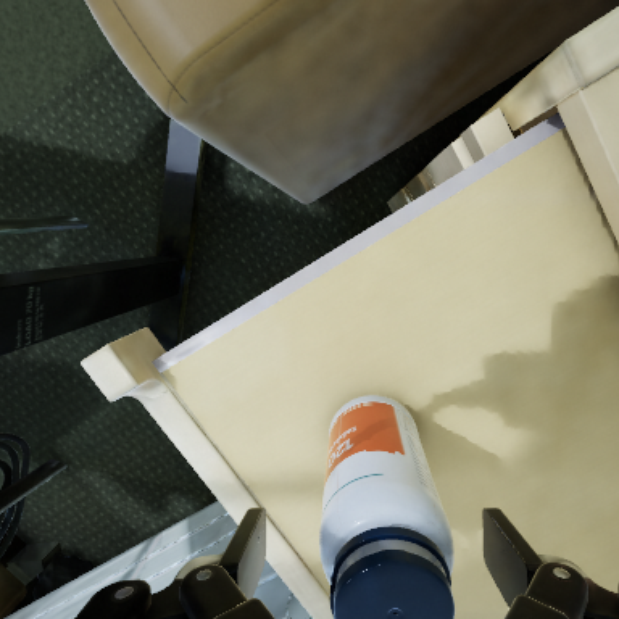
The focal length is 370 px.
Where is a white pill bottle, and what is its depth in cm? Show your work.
Location: (386, 479)
Opposite edges: (322, 506), (443, 506)
Span in the image = 443 - 322 = 121 px
Actual span: about 4.7 cm
Distance = focal length * actual span / span in the image = 370 * 4.7 / 121 = 14.4 cm
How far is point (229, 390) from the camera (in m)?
0.212
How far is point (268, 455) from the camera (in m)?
0.221
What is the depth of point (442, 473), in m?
0.224
